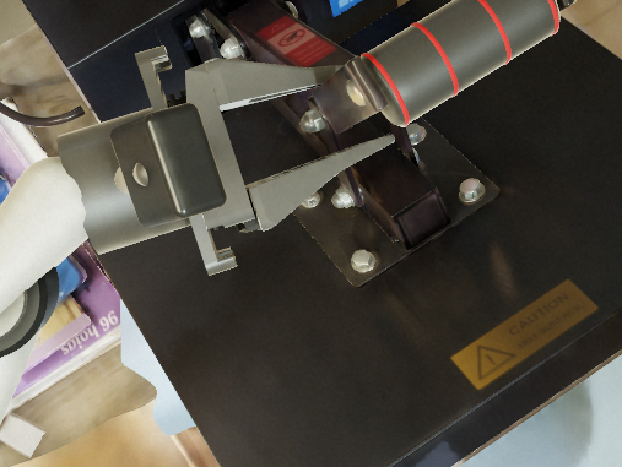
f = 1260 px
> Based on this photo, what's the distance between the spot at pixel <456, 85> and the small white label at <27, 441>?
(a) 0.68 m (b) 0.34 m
a
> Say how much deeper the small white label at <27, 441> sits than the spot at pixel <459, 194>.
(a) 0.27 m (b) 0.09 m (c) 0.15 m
a
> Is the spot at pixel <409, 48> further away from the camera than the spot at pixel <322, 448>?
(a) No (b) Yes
a
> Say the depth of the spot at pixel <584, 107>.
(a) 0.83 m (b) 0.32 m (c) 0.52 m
a
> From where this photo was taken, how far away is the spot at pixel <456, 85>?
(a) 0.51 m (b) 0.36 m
a
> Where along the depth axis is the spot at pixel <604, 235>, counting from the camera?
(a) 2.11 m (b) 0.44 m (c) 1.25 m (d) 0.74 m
d
